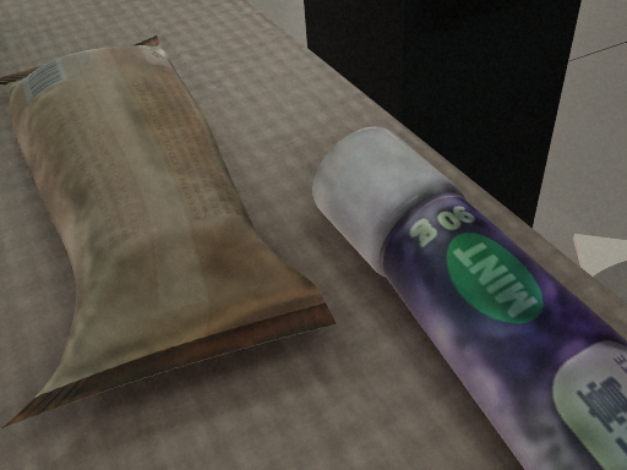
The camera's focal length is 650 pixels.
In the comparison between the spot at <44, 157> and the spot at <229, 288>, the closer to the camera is the spot at <229, 288>.
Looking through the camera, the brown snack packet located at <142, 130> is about 0.214 m away.
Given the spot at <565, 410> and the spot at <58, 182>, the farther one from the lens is the spot at <58, 182>.
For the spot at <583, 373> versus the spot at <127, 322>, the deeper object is the spot at <127, 322>.
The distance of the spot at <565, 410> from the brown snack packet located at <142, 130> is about 0.151 m.
